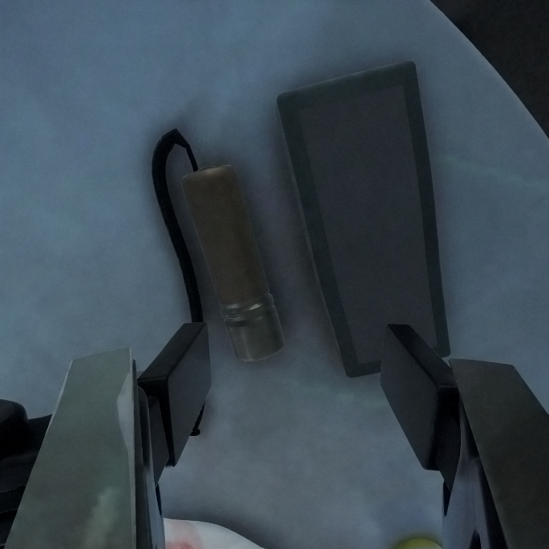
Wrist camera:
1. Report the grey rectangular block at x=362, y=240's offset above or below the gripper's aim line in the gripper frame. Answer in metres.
Move the gripper 0.028 metres up.
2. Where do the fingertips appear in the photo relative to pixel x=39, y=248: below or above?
The fingertips appear below pixel x=39, y=248 in the photo.
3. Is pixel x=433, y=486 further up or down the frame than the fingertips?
Pixel x=433, y=486 is further down in the frame.
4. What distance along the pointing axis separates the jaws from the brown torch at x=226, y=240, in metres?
The brown torch at x=226, y=240 is 0.049 metres ahead.
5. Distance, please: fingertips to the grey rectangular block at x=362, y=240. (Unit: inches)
It measures 2.4 inches.
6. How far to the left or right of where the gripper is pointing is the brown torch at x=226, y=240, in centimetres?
Close to 2.8 centimetres left.
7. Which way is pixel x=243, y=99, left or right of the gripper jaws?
Left, no doubt.
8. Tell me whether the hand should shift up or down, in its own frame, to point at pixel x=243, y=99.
Go up.
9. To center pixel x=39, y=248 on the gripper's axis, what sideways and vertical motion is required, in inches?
You'd move 5.0 inches left and 0.8 inches up.
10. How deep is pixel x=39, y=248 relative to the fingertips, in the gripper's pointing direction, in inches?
Estimated 2.9 inches.
